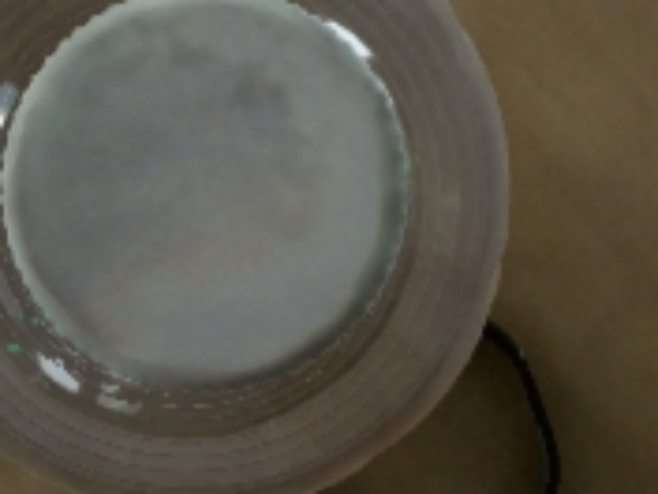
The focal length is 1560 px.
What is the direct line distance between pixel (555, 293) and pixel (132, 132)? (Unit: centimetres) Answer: 21.2
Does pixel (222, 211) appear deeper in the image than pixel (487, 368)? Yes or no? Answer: No.
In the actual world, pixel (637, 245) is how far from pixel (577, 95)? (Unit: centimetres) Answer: 3.1
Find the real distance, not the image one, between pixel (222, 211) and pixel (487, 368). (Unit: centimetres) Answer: 20.7
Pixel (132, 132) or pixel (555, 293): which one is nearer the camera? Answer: pixel (132, 132)
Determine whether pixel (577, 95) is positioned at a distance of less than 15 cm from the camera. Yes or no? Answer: No.
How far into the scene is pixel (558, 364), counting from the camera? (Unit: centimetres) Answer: 30.8
